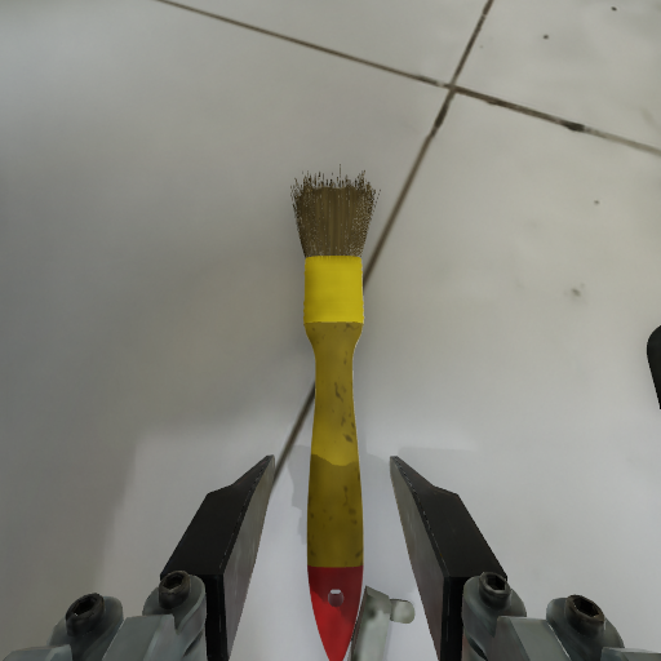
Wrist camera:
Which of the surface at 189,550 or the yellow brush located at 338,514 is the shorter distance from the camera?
The surface at 189,550.
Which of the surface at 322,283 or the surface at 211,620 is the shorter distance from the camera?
The surface at 211,620.
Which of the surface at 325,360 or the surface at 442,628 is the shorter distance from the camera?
The surface at 442,628.
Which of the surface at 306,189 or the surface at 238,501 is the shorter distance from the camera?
The surface at 238,501.
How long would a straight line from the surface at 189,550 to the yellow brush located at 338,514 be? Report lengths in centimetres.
6.3 centimetres.
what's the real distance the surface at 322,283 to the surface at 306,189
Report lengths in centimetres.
4.9 centimetres.
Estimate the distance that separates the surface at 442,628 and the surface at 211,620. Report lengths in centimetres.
4.6 centimetres.
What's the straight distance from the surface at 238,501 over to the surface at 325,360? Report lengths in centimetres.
6.5 centimetres.
